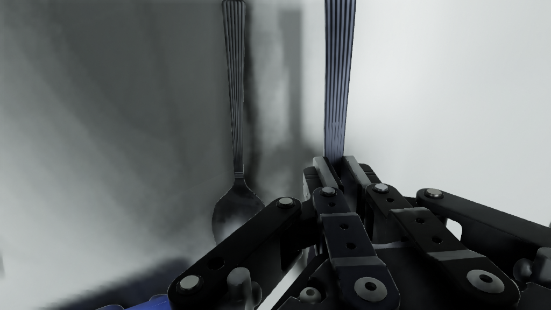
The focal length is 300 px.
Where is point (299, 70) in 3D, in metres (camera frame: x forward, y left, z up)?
(0.192, -0.015, 0.053)

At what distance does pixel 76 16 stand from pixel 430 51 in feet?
0.705

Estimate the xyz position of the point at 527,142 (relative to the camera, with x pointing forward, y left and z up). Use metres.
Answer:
(0.214, -0.178, 0.009)

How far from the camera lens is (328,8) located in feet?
0.438

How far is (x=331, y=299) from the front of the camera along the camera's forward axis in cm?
7.3

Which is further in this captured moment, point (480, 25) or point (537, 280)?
point (480, 25)

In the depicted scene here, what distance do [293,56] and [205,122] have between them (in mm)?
71

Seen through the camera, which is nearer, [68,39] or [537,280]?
[537,280]

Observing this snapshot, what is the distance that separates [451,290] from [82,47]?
0.216 metres

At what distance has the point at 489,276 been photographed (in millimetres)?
67

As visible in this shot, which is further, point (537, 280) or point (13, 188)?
point (13, 188)

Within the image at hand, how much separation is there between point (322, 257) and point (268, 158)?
122 millimetres

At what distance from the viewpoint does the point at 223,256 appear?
0.297 ft

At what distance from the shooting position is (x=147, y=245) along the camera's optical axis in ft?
0.764

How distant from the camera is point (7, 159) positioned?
205mm

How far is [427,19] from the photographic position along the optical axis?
0.184 m

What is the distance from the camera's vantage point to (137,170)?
0.694 feet
